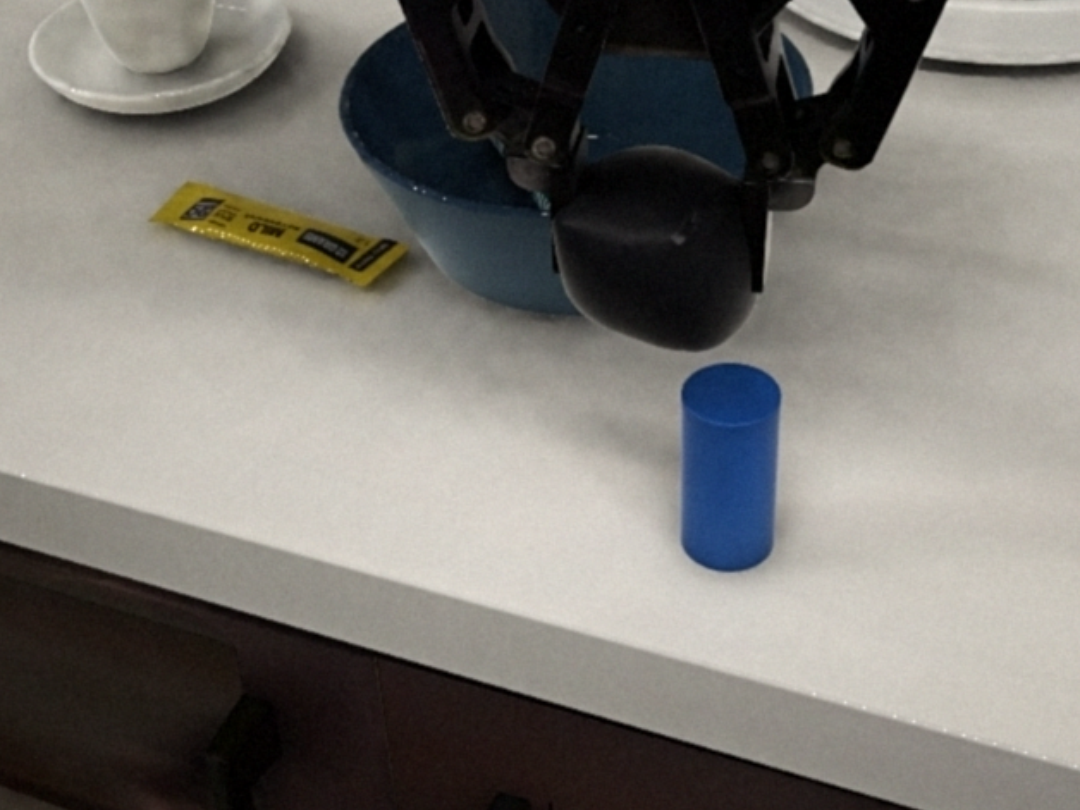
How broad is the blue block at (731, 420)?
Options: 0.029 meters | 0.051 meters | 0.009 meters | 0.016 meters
0.029 meters

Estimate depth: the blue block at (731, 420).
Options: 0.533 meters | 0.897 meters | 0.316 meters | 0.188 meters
0.533 meters

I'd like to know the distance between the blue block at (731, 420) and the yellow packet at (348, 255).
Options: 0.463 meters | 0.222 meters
0.222 meters

